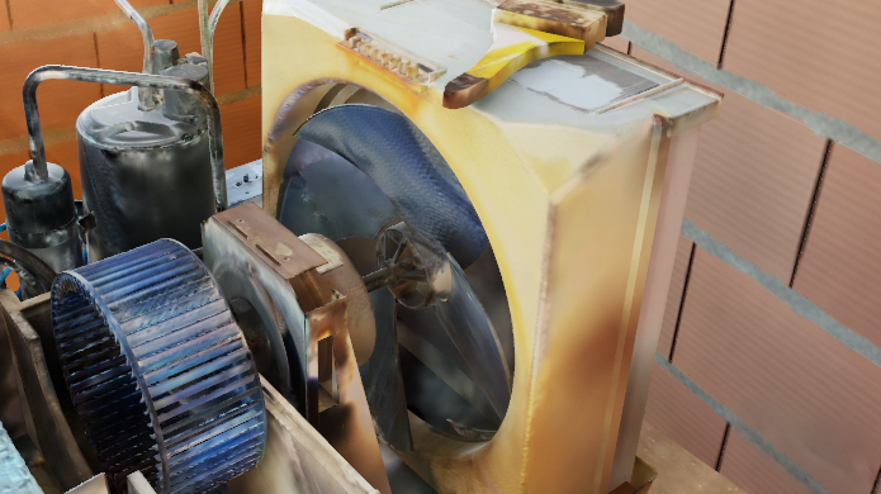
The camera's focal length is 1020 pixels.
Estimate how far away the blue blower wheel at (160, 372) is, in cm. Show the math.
True size ~ 16.6 cm
Edge pixels: (117, 254), (204, 492)
Size in the image = sqrt((204 - 117)**2 + (492 - 254)**2) = 253 px
Distance from the camera = focal length * true size / size in the image = 1020 * 16.6 / 253 = 66.9 cm
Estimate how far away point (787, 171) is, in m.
1.087
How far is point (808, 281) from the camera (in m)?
1.099
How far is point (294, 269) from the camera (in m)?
0.673
